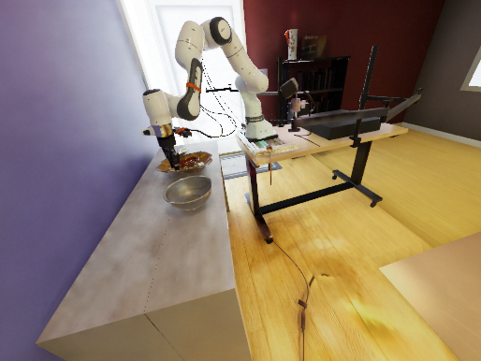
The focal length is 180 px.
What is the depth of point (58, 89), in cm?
58.5
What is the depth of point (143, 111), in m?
1.31
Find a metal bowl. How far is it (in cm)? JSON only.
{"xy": [201, 188], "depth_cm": 82.3}
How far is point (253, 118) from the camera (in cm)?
116.0
